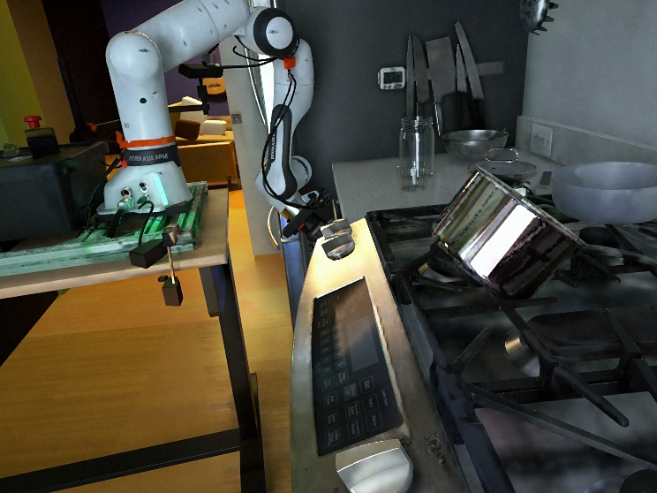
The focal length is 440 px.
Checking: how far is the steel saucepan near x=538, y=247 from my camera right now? Its depth is about 18.8 inches.
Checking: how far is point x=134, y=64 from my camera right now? Its depth is about 35.1 inches.
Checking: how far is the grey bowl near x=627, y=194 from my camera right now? Its depth is about 25.2 inches.
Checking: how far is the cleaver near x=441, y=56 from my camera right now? Its depth is about 53.9 inches.
